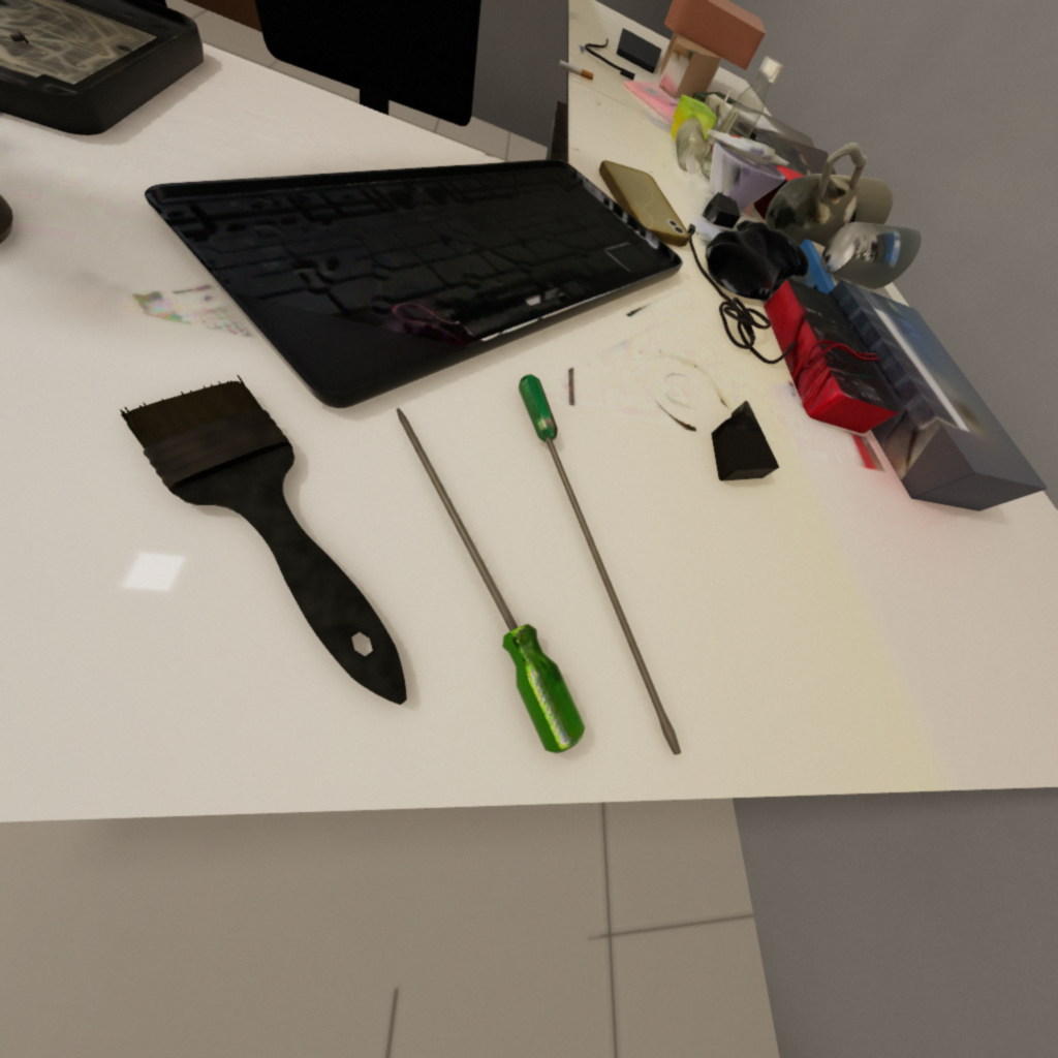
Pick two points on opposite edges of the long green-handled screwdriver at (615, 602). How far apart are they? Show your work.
Actual span ≈ 23.8 cm
Edge pixels: (525, 375), (676, 754)
Span in the image = √((676 - 525)² + (754 - 375)²) = 408 px
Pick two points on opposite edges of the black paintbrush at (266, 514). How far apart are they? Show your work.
Actual span ≈ 18.1 cm
Edge pixels: (175, 396), (405, 692)
Span in the image = √((405 - 175)² + (692 - 396)²) = 375 px
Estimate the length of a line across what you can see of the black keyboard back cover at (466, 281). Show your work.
Actual span ≈ 39.6 cm
Edge pixels: (226, 297), (679, 268)
Span in the image = √((679 - 226)² + (297 - 268)²) = 454 px
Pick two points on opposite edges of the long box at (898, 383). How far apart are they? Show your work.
Actual span ≈ 28.3 cm
Edge pixels: (830, 291), (989, 507)
Span in the image = √((989 - 830)² + (507 - 291)²) = 268 px
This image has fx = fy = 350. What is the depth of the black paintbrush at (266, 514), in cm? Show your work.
Depth = focal length · actual span / span in the image = 350 · 18.1 / 375 = 16.9 cm
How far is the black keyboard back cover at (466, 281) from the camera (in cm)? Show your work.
Depth = focal length · actual span / span in the image = 350 · 39.6 / 454 = 30.5 cm
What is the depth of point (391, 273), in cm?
25.7
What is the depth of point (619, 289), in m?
0.324
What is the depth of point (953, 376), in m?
0.374
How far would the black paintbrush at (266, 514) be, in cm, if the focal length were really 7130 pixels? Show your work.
Depth = focal length · actual span / span in the image = 7130 · 18.1 / 375 = 344.1 cm
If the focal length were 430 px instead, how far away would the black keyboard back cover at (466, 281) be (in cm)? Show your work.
Depth = focal length · actual span / span in the image = 430 · 39.6 / 454 = 37.5 cm
